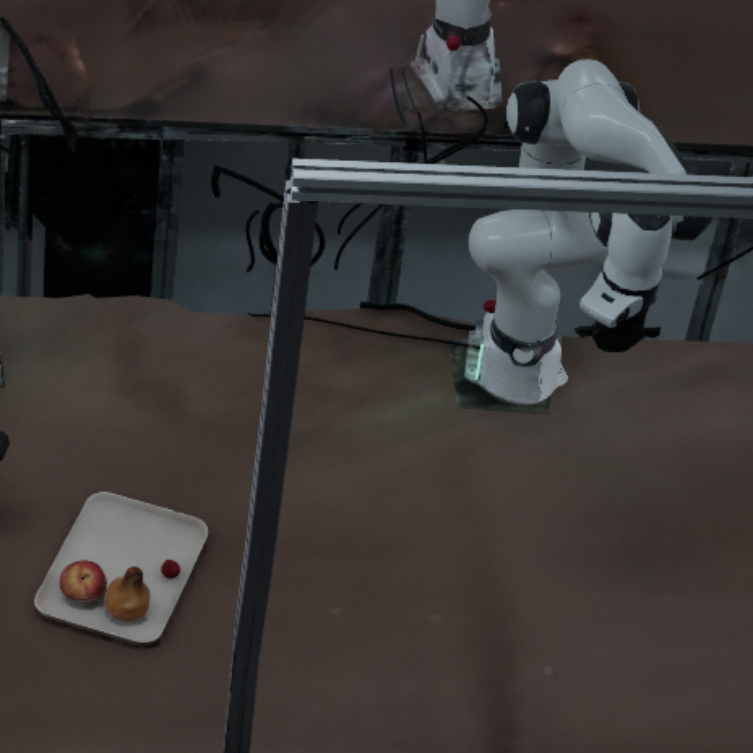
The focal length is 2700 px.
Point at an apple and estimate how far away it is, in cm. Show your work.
Pixel: (78, 581)
Edges: (60, 580), (106, 580)
Apparent size = 106 - 60 = 46 px
True size ≈ 7.7 cm
Distance from the camera = focal length * true size / apparent size = 2700 * 7.7 / 46 = 452.0 cm
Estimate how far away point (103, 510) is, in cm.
463.4
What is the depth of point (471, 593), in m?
4.56
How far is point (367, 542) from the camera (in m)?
4.63
